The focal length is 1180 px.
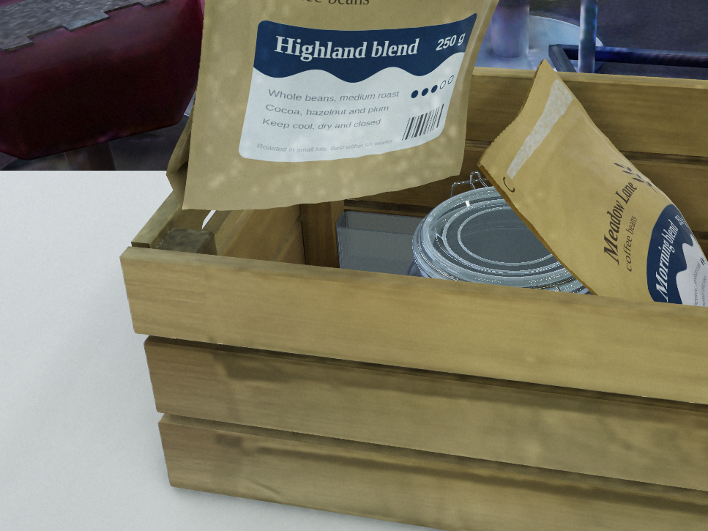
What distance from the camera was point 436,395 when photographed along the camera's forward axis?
515 millimetres

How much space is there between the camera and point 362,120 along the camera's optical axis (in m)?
0.415

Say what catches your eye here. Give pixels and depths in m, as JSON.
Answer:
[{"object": "paper bag", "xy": [553, 197], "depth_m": 0.548}]

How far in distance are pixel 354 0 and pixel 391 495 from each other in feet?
0.856

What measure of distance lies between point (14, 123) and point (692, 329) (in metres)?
1.694

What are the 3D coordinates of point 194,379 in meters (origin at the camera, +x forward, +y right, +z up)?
(0.550, -0.074, -0.053)

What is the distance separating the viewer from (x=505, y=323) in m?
0.484

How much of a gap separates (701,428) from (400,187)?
16.0 cm

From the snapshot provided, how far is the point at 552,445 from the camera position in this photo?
51.2 centimetres

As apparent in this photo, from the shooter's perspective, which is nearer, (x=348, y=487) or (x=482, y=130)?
(x=348, y=487)

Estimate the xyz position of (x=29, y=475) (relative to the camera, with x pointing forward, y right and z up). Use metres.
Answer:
(0.609, -0.166, -0.107)

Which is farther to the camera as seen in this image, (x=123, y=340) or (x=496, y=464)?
(x=123, y=340)

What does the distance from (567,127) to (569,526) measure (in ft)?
0.651

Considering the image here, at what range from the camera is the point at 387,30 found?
1.284 ft

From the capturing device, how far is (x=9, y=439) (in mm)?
633

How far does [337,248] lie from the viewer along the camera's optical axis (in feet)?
2.377

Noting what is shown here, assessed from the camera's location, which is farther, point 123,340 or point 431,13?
point 123,340

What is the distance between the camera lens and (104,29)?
2060mm
